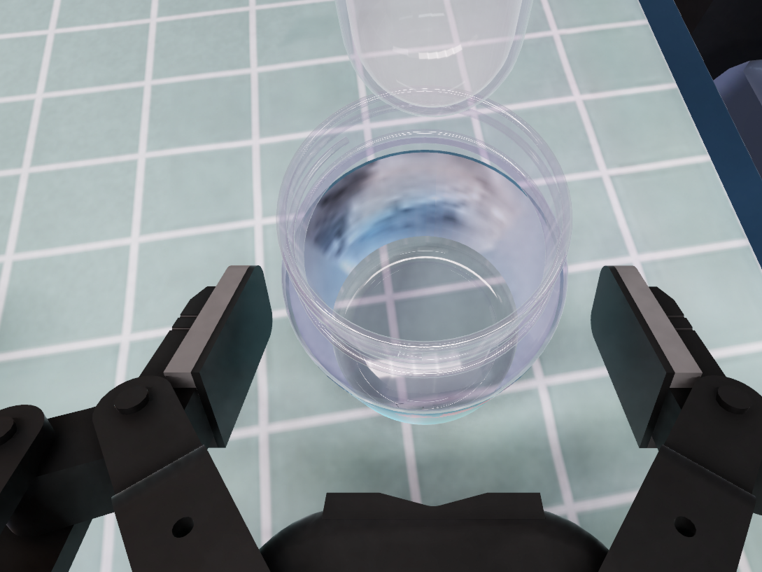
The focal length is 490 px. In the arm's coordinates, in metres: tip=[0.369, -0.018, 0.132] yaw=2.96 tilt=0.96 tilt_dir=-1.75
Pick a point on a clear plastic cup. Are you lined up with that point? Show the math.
Clear plastic cup: pixel (442, 190)
Spot straight below the gripper: (429, 320)
Error right in the picture ~ 0.004 m
Error up in the picture ~ 0.029 m
Picture right, in the arm's axes = (cos(yaw), sin(yaw)) = (cos(2.96), sin(2.96)) = (-0.984, 0.181)
Picture up, in the arm's axes = (-sin(yaw), cos(yaw)) = (-0.181, -0.984)
Move = error right * picture right + error up * picture up = 0.004 * (-0.984, 0.181) + 0.029 * (-0.181, -0.984) = (-0.009, -0.028) m
Goal = tip + move = (0.369, -0.018) + (-0.009, -0.028) = (0.360, -0.046) m
Distance to move = sqrt((-0.009)**2 + (-0.028)**2) = 0.029 m
Lined up (within 0.02 m)? 0.029 >= 0.02, so no
